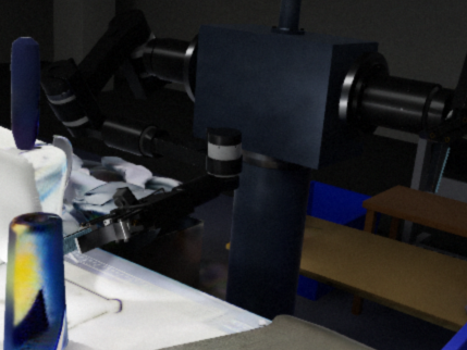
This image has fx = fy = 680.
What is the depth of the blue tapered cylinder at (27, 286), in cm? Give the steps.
True span ≈ 6.8 cm
Edge pixels: (5, 286), (65, 286)
Span in the image = 65 − 5 = 60 px
Depth = focal length × true span ÷ span in the image = 680 × 6.8 ÷ 60 = 77.1 cm
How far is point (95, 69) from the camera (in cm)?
140.6
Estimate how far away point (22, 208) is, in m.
0.85
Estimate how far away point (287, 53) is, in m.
1.24
